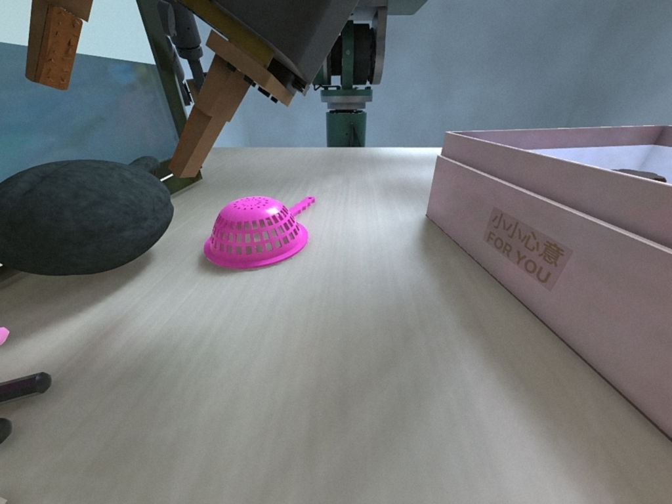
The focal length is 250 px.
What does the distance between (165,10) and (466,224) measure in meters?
0.658

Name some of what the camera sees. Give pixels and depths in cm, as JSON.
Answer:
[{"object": "pink toy strainer", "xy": [235, 216], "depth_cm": 16.4}]

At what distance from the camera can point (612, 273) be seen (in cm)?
9.1

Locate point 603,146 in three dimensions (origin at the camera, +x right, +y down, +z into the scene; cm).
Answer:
(22.5, -8.9, 21.3)

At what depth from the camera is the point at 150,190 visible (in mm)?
155

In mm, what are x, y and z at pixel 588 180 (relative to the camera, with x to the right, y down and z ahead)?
(98, -28, 98)

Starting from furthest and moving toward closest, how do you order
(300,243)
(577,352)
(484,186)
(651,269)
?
(300,243) > (484,186) > (577,352) > (651,269)

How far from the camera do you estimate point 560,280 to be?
0.111 metres

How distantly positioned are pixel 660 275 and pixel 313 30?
5.68 inches

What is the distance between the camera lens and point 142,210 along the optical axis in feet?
0.480

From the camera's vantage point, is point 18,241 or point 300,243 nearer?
point 18,241

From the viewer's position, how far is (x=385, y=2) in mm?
478

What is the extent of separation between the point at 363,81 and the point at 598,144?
48.6 centimetres

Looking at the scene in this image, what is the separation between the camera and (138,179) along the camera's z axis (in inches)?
5.99

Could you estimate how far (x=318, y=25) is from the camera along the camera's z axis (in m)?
0.097

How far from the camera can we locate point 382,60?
0.527 meters

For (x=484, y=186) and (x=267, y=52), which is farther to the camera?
(x=484, y=186)

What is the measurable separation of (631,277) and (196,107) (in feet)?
0.605
